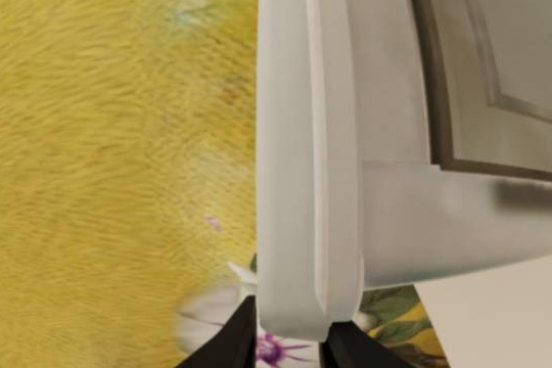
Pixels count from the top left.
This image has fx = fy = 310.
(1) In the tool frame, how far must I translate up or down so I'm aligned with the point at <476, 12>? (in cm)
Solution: up by 11.6 centimetres
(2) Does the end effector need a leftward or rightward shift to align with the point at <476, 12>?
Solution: right
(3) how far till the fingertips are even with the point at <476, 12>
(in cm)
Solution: 1.7 centimetres
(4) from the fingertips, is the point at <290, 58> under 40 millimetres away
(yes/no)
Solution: no
